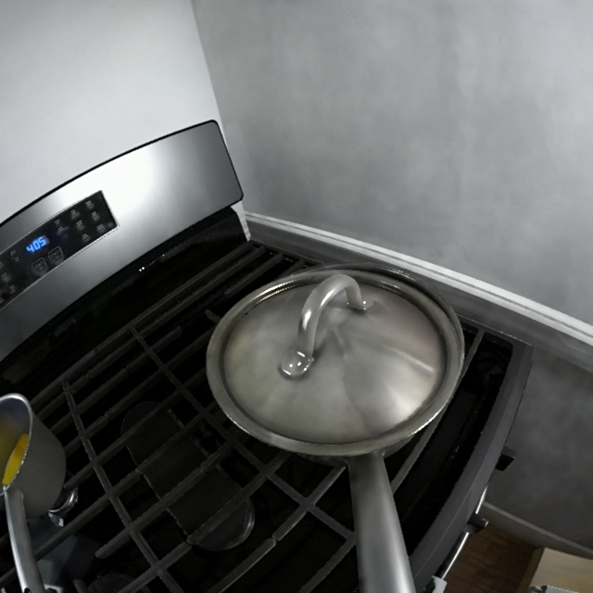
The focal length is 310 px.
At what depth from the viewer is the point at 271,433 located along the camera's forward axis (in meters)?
0.169

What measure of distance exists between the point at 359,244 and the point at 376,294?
0.972ft

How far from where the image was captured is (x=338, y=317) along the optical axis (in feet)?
0.765

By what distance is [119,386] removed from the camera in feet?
1.439

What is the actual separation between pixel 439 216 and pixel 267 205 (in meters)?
0.401

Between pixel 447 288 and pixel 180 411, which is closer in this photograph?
pixel 180 411

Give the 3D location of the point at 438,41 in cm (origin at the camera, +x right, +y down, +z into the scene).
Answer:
(17.2, -30.8, 25.2)

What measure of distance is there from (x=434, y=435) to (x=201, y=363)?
1.143ft

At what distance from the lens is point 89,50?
34.2 cm

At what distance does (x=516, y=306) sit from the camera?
14.70 inches

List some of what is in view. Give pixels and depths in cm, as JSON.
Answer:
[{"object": "steel pot lid", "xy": [377, 338], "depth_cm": 21.3}, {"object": "stove grate", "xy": [123, 373], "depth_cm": 37.9}]

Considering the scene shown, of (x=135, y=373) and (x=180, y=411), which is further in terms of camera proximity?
(x=135, y=373)

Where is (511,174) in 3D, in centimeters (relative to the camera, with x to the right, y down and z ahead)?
(26.7, -15.1, 29.6)

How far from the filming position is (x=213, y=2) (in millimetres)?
399

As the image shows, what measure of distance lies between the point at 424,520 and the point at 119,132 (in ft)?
2.456

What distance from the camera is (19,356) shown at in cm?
35.2

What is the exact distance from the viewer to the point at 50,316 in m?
0.365

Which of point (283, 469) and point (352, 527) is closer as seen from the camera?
point (352, 527)
